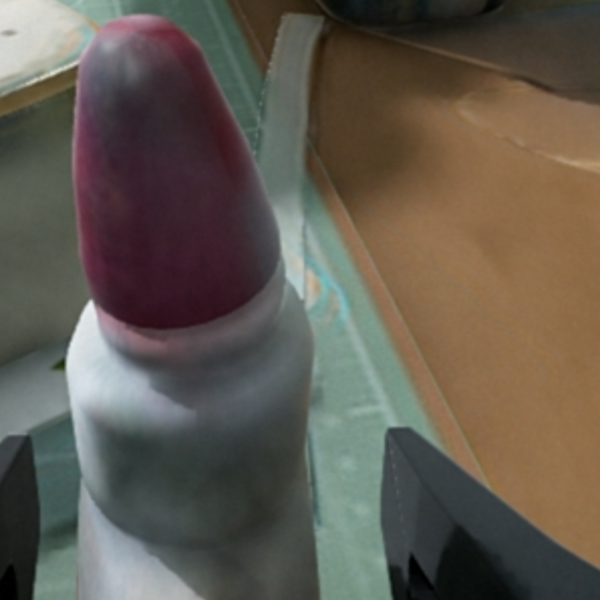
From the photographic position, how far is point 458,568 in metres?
0.087

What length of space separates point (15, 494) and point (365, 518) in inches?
3.16

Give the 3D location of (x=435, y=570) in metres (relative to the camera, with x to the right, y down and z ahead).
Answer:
(0.013, 0.025, 0.094)

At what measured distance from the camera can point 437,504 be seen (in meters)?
0.092

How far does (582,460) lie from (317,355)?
2.08 inches

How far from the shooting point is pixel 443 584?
92 mm

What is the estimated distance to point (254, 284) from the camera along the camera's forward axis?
69 millimetres

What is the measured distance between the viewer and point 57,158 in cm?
16.3

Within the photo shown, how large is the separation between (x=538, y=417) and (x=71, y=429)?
0.295 ft

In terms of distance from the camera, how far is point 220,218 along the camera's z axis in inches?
2.53

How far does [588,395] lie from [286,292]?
134 mm

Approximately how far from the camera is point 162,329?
2.68 inches

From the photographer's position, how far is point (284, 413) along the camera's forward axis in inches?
2.89

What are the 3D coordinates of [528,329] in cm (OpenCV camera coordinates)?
(4.9, 0.6, 20.9)

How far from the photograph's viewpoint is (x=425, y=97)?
0.280m

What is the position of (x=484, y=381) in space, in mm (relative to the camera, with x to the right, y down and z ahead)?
(37, 16, 197)
